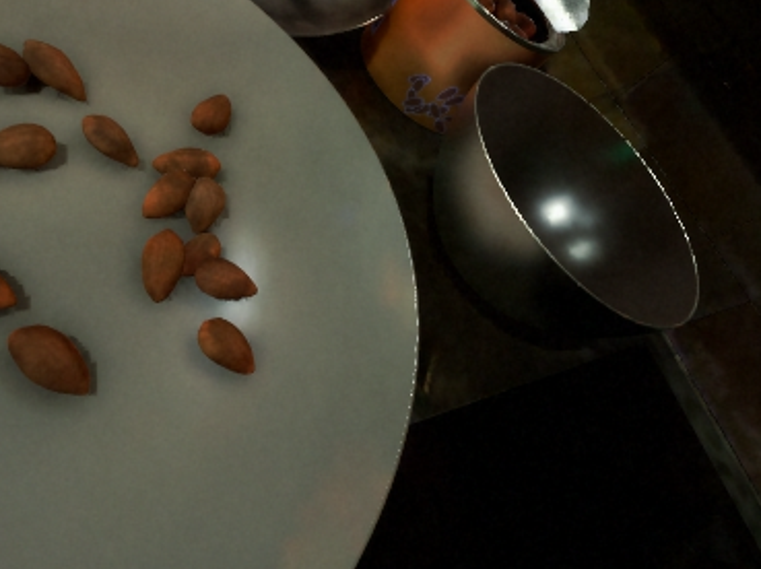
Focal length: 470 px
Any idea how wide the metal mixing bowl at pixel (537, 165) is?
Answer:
11.5 centimeters
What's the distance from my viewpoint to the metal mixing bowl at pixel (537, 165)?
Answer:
24.4 centimeters
